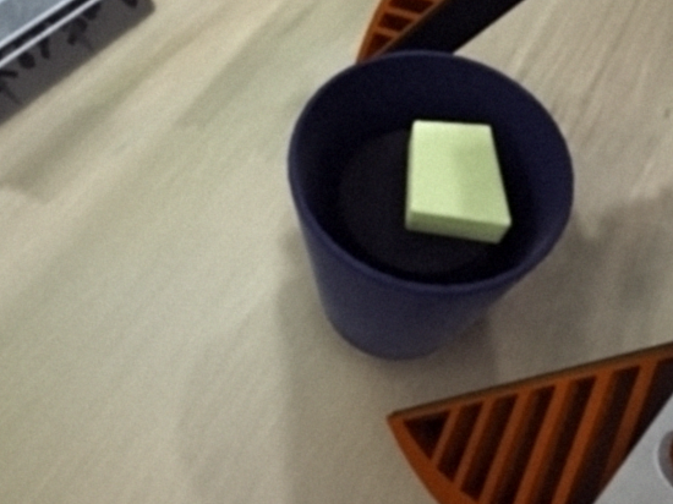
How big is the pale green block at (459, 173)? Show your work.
Actual size: about 3.2 cm
Opposite edges: (457, 237), (462, 124)
Size in pixels = sqrt((462 - 457)^2 + (237 - 124)^2) = 113 px
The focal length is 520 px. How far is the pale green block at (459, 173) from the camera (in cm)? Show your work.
Depth = focal length * actual size / size in pixels = 520 * 3.2 / 113 = 14.7 cm
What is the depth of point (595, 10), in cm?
29.9
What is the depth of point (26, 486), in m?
0.170
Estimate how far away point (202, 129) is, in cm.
23.9
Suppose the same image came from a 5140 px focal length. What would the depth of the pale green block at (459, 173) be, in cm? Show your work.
Depth = focal length * actual size / size in pixels = 5140 * 3.2 / 113 = 145.6 cm
